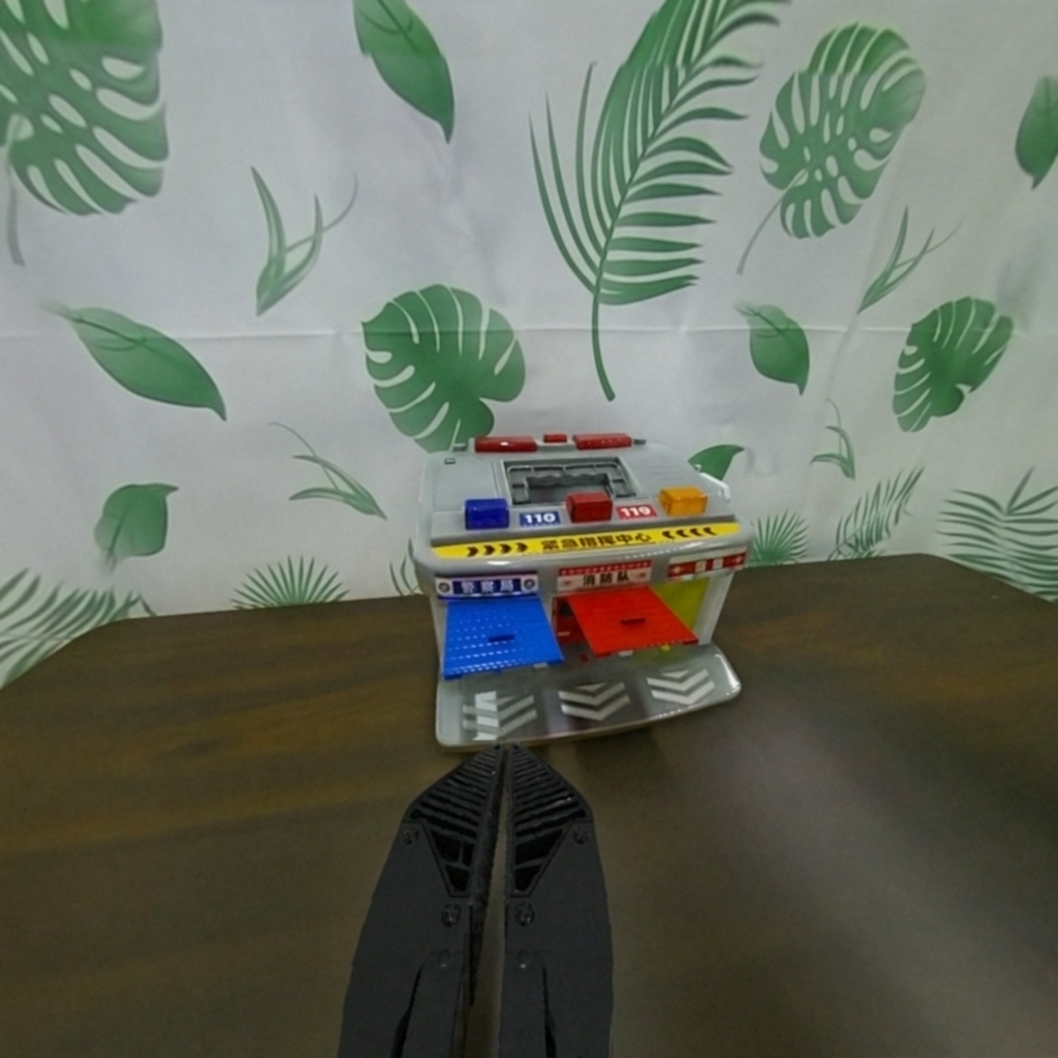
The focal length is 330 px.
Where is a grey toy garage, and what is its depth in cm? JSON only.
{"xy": [491, 589], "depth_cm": 19.3}
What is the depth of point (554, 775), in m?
0.121
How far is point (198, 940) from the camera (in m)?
0.150
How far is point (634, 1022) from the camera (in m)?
0.132
